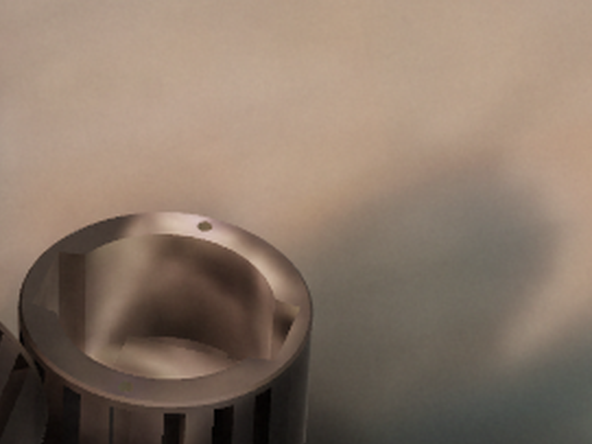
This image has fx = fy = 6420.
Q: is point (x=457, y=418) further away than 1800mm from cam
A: Nope.
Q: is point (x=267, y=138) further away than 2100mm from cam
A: Nope.
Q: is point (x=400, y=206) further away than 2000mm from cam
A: Nope.
